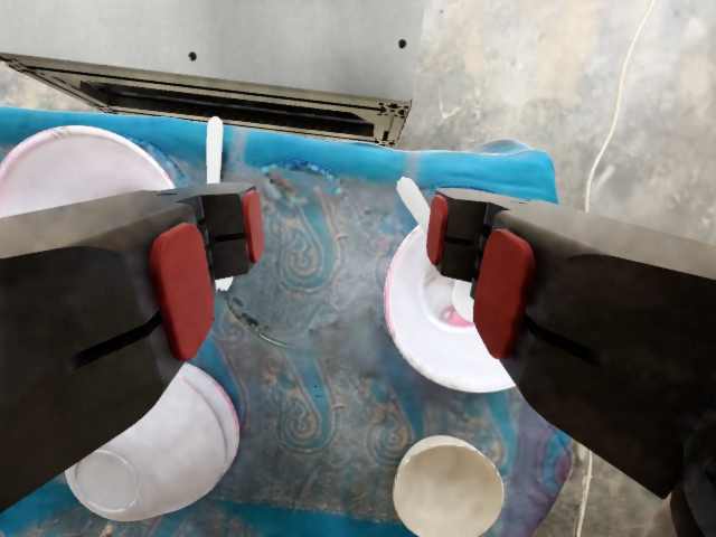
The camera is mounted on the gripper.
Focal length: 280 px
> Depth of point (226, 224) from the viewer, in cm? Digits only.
12.3
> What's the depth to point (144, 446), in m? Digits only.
0.236
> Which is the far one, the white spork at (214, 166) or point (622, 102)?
point (622, 102)
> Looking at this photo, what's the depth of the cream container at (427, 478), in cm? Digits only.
29.2
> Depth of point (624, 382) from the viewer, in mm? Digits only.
53
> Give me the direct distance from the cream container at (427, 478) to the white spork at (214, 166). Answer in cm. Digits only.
37.1
